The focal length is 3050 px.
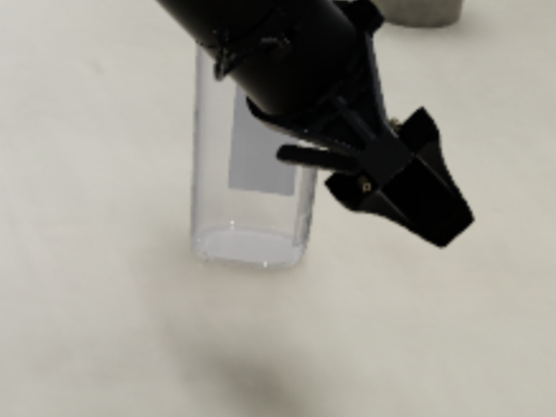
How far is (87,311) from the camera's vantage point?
1527 mm

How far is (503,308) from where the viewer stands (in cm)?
157.5

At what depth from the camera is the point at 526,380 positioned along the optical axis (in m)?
1.488

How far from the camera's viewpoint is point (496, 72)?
6.449 ft

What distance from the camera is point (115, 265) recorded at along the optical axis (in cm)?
158.9

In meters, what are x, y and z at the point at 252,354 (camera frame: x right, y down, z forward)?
(-0.012, 0.071, 1.491)

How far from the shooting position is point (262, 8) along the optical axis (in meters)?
1.337

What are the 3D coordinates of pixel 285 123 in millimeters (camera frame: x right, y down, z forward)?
(3, -38, 1374)

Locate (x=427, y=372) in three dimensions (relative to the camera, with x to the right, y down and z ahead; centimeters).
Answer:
(7.3, 8.0, 148.7)

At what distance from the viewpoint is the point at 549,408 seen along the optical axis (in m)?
1.458

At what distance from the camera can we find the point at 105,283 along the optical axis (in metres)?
1.565

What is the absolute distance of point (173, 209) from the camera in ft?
5.499
